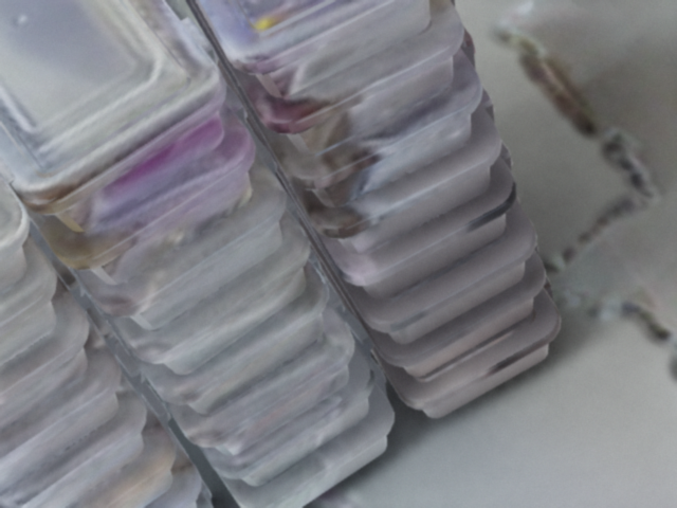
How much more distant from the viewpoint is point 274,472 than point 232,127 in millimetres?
~147 mm

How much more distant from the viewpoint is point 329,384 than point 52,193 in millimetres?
~156 mm

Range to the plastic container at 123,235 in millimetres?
~689 mm

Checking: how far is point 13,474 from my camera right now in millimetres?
~753 mm

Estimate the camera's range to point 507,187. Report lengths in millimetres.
~782 mm

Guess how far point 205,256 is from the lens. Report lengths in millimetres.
~718 mm

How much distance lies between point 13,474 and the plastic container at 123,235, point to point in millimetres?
~109 mm

